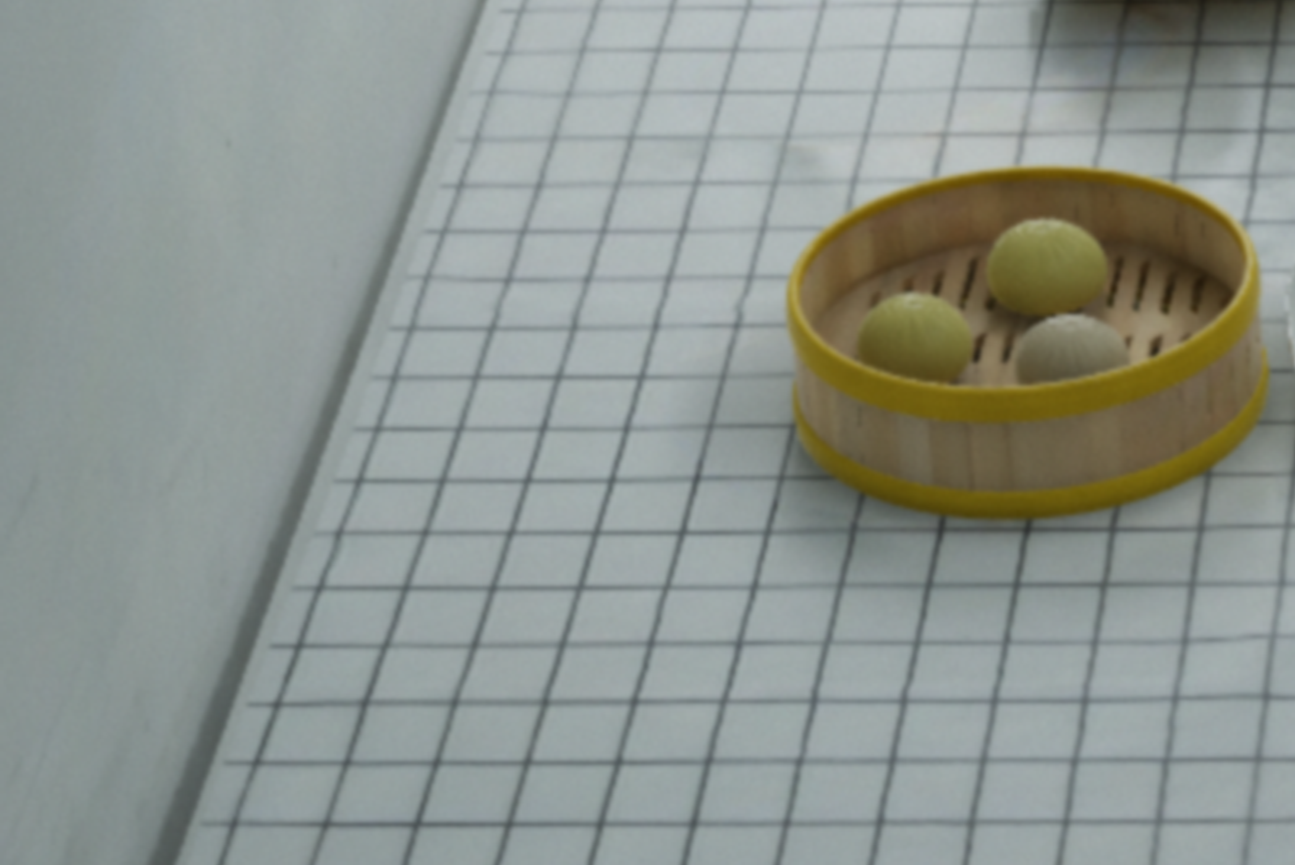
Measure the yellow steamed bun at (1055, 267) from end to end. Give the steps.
Actual size ≈ 5.5 cm
Endpoints: (988, 267), (1106, 267)
Apparent size = 1106 - 988 = 118 px
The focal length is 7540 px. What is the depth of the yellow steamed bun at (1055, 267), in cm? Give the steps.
Depth = focal length × actual size / apparent size = 7540 × 5.5 / 118 = 351.4 cm
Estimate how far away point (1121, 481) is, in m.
3.41
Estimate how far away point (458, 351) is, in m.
3.58
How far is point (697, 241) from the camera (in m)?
3.66
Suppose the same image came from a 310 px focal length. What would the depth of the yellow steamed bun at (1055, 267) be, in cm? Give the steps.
Depth = focal length × actual size / apparent size = 310 × 5.5 / 118 = 14.4 cm
